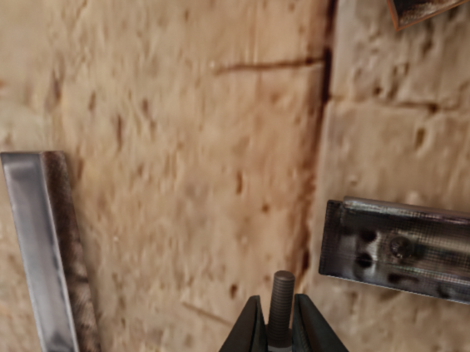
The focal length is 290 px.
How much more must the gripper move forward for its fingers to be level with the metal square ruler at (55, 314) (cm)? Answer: 4.4
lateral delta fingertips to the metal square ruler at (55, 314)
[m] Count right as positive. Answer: -0.112
